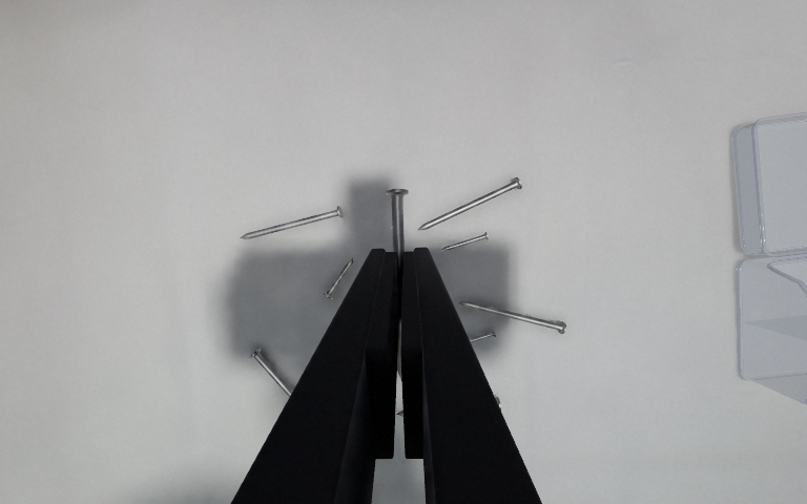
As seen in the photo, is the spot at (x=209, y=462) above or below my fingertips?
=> The spot at (x=209, y=462) appears below the fingertips in the photo.
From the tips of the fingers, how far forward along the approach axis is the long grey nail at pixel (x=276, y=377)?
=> Around 1.7 inches to go.
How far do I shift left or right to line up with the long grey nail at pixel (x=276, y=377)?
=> 2.8 inches to the left or so.
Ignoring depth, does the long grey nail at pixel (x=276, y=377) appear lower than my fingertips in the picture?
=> Yes.
